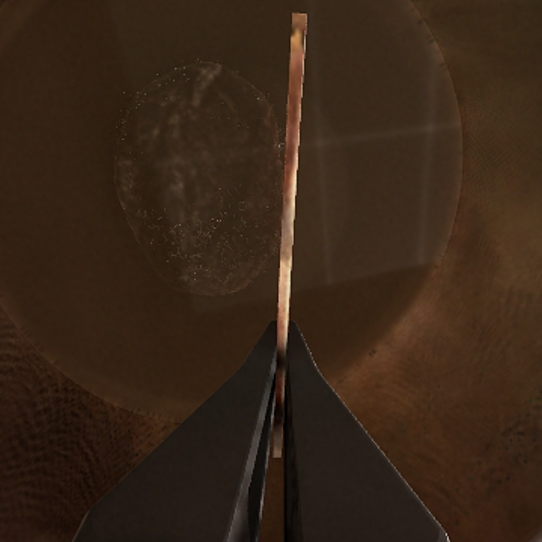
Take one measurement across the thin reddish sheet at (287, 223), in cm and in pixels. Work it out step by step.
True span ~ 12.5 cm
Opposite edges: (275, 457), (299, 13)
Span in the image = sqrt((299 - 275)**2 + (457 - 13)**2) = 445 px
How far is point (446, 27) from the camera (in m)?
0.10
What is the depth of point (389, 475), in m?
0.05
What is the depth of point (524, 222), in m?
0.11
